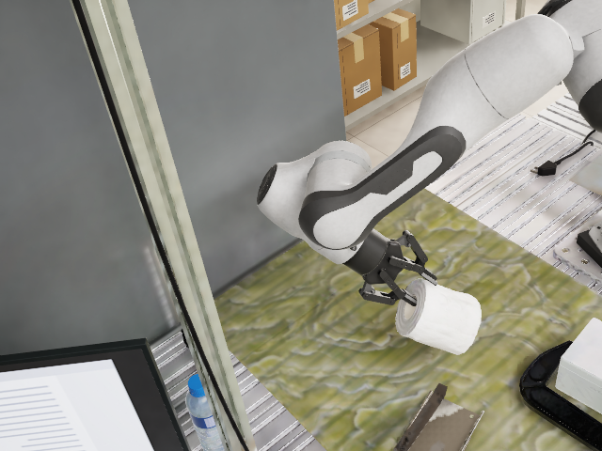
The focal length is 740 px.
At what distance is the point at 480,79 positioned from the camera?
3.037 feet

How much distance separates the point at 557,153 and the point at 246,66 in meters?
0.838

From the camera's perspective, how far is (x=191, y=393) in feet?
3.750

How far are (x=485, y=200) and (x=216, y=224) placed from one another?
0.618m

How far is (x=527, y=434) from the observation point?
3.966ft

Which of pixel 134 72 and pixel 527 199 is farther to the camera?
pixel 527 199

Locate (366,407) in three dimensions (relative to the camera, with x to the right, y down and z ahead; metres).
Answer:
(0.113, 0.316, 1.282)

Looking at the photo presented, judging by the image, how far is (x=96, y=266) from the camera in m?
1.273

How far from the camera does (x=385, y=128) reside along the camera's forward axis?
10.419 feet

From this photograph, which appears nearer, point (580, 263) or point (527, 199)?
point (580, 263)

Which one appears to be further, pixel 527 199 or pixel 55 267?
pixel 527 199

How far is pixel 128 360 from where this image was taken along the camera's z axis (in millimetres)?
911

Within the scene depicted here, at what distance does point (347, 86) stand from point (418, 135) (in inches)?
82.47

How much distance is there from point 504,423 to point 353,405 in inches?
10.05

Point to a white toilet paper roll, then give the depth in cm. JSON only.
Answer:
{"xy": [443, 318], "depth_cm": 122.2}

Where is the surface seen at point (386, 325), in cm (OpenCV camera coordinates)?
(16.3, 19.1, 141.1)

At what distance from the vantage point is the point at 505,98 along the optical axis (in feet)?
3.038

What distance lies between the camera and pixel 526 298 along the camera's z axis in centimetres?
142.1
